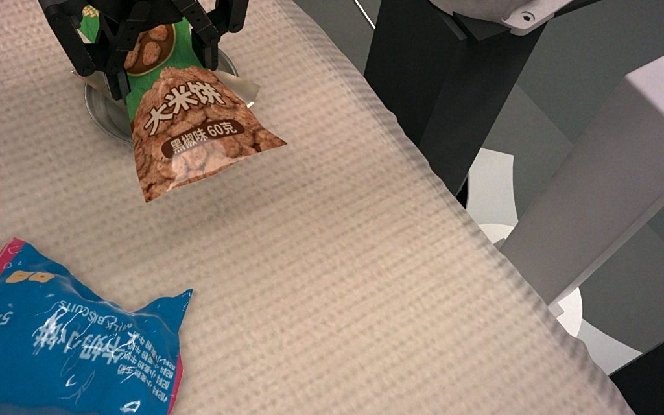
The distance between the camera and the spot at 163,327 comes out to 49.0cm.
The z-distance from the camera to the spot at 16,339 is 45.4cm.
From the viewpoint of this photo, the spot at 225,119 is 46.7cm away.
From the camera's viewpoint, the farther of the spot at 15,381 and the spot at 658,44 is the spot at 658,44.
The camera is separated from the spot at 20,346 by 45.3cm.
